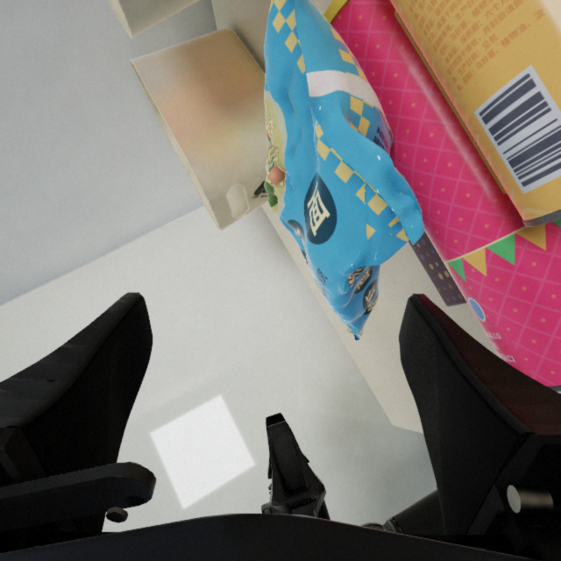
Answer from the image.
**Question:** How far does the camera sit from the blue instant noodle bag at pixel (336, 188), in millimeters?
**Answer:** 165mm

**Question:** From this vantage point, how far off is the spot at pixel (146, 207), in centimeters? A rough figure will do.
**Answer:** 94cm

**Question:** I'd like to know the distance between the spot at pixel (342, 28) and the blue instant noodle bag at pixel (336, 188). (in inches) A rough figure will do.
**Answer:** 3in

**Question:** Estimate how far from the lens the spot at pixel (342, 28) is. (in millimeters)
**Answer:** 192mm

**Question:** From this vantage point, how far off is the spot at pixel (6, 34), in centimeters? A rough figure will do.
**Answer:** 49cm

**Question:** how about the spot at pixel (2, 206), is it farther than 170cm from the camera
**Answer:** No

